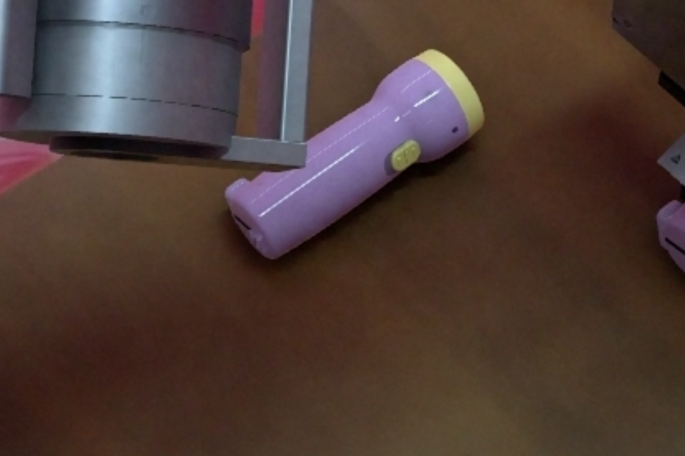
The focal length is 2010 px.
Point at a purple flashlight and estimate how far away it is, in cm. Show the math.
Location: (275, 214)
Opposite edges: (245, 235), (468, 78)
Size in pixels = √((468 − 245)² + (235 − 78)²) = 273 px
True size ≈ 12.3 cm
Depth = focal length × true size / size in pixels = 2010 × 12.3 / 273 = 90.6 cm
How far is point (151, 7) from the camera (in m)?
0.517
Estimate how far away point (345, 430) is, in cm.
85.7
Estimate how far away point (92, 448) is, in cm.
85.5
